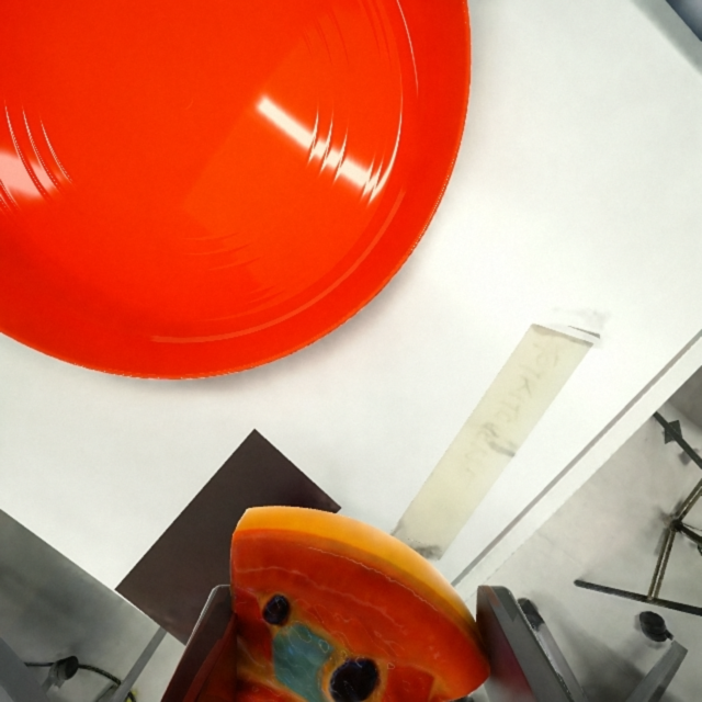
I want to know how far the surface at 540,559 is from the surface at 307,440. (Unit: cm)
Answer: About 121.6 cm.
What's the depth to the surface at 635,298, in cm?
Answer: About 13.7 cm.
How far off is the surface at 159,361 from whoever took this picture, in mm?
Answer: About 119 mm.
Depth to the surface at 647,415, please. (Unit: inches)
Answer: About 5.6 in.
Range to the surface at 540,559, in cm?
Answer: About 105.3 cm.
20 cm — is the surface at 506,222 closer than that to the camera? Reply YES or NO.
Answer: YES.
